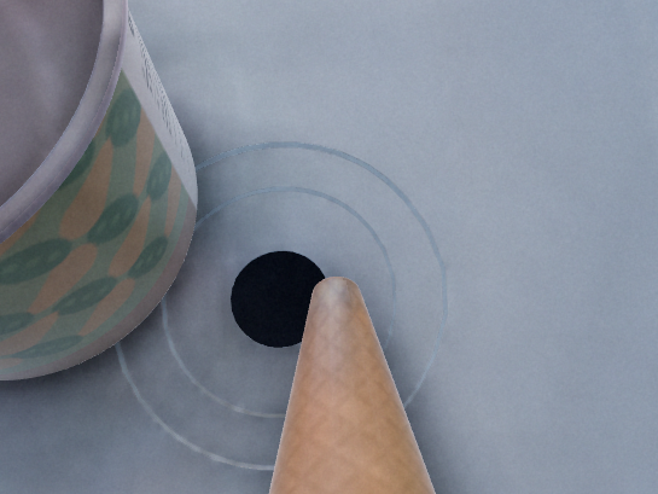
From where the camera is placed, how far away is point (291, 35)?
0.138 metres

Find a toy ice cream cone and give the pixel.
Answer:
(337, 419)

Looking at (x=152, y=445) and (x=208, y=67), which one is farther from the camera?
(x=208, y=67)

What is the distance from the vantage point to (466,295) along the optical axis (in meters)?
0.123

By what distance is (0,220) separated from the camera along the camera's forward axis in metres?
0.066

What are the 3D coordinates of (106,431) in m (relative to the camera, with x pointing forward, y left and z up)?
(0.116, 0.038, -0.031)

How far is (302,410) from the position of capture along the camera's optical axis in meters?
0.090

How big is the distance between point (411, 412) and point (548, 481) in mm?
25

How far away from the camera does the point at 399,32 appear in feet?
0.452

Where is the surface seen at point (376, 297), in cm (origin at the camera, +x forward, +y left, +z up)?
(12.6, -0.9, -0.9)

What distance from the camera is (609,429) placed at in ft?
0.381

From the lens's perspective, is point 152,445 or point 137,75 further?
point 152,445

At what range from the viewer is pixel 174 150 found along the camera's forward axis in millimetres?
106

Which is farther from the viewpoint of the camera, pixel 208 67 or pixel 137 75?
pixel 208 67

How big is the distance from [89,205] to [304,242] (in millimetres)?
54

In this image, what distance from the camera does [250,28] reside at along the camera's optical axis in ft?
0.453

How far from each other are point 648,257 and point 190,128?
0.089 meters

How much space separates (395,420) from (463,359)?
34 mm
